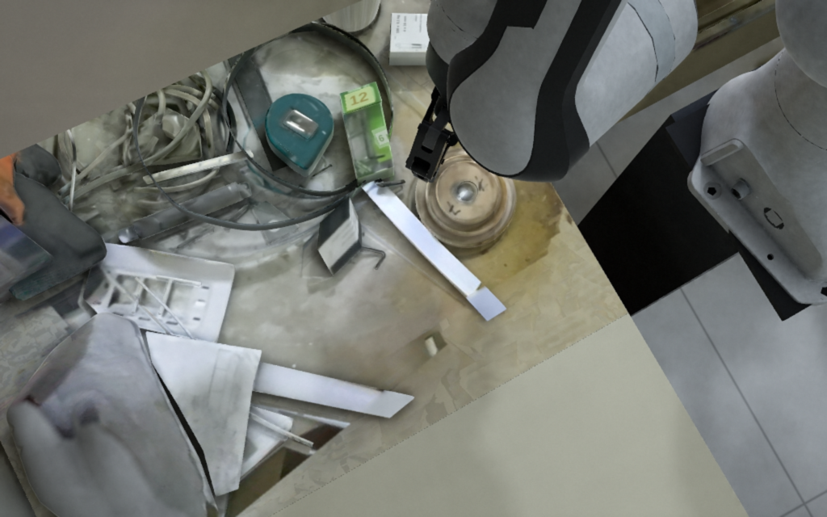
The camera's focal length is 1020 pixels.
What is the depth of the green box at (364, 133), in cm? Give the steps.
Actual span ≈ 3.7 cm
Opposite edges: (347, 137), (386, 129)
Span in the image = √((386 − 347)² + (137 − 129)²) = 40 px
Depth = focal length × actual span ÷ span in the image = 1020 × 3.7 ÷ 40 = 94.3 cm
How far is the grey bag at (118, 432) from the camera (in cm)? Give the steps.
Actual span ≈ 13.5 cm
Opposite edges: (26, 475), (173, 407)
Span in the image = √((173 − 26)² + (475 − 407)²) = 162 px
Depth = focal length × actual span ÷ span in the image = 1020 × 13.5 ÷ 162 = 85.0 cm
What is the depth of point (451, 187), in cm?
94.5
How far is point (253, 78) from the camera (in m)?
0.988
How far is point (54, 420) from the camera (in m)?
0.886
